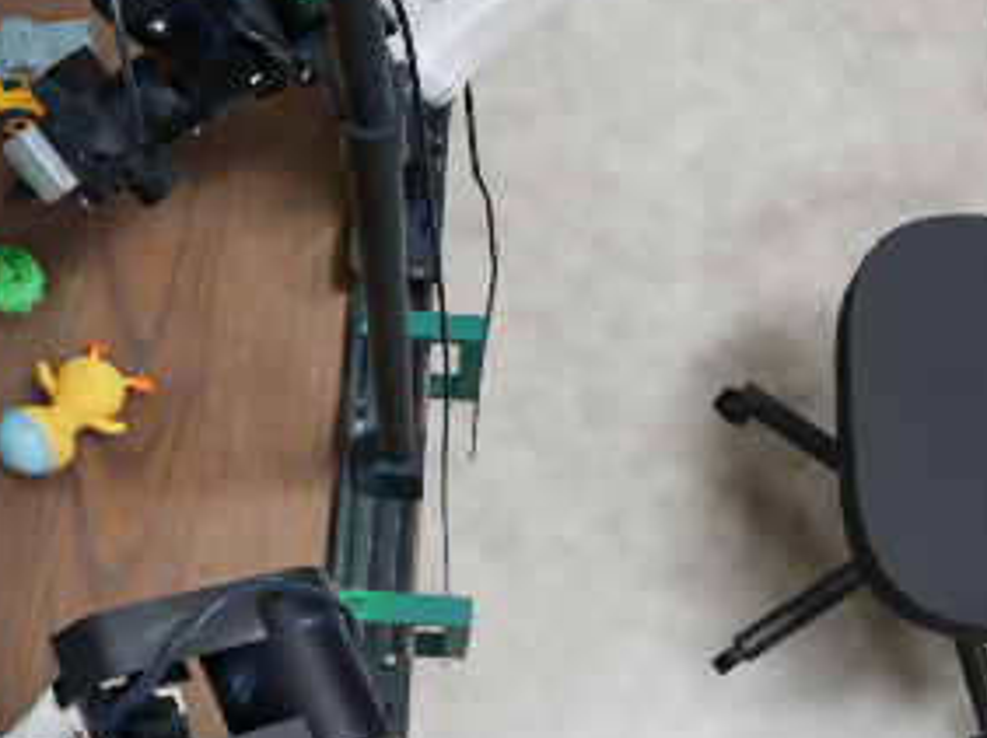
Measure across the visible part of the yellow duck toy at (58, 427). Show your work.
Physical size ≈ 10.0 cm
Opposite edges: (23, 472), (108, 364)
Size in pixels = √((108 − 23)² + (472 − 364)²) = 137 px
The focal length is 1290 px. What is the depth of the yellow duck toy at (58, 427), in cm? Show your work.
Distance from the camera = focal length × physical size ÷ size in pixels = 1290 × 10.0 ÷ 137 = 94.2 cm
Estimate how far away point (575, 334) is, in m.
1.87
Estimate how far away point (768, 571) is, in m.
1.80
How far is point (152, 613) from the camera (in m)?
0.48
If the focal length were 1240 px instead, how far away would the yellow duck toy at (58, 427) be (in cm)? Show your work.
Distance from the camera = focal length × physical size ÷ size in pixels = 1240 × 10.0 ÷ 137 = 90.5 cm
